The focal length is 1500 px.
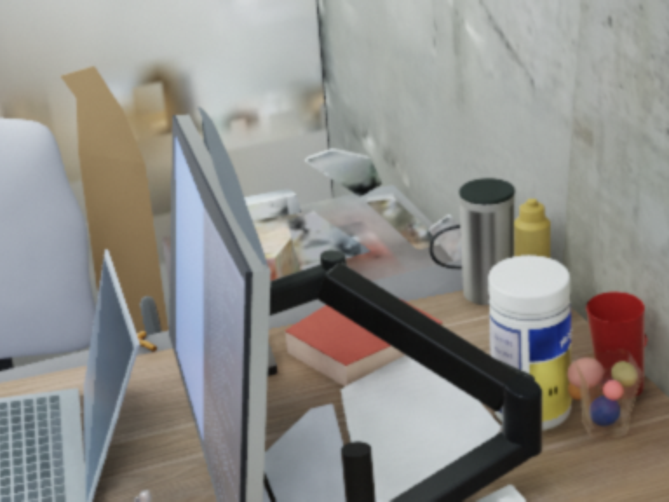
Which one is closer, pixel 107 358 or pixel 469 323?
pixel 107 358

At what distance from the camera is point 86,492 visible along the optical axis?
1.996m

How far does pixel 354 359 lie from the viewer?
2191 mm

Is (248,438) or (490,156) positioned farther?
(490,156)

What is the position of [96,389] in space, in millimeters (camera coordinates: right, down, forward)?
(-323, 188, 2050)

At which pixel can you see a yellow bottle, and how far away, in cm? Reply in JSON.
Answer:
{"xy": [525, 243], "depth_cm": 227.8}

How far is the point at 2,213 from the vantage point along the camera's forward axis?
269.8cm

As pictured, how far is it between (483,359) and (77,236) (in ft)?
3.778

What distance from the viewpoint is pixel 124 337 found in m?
1.967

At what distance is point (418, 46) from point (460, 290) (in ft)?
1.996

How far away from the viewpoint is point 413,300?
95.07 inches

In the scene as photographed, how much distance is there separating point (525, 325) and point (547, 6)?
1.751ft

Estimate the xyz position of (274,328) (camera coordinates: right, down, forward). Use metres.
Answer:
(-0.095, 0.122, 2.369)

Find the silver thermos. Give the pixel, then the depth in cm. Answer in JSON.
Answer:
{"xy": [485, 199], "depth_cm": 230.7}

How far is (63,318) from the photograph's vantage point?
2.821m

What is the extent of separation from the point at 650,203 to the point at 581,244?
0.257 meters

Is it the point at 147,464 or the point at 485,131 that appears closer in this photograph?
the point at 147,464

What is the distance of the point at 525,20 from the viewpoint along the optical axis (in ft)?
7.680

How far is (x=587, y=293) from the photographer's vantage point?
7.648 feet
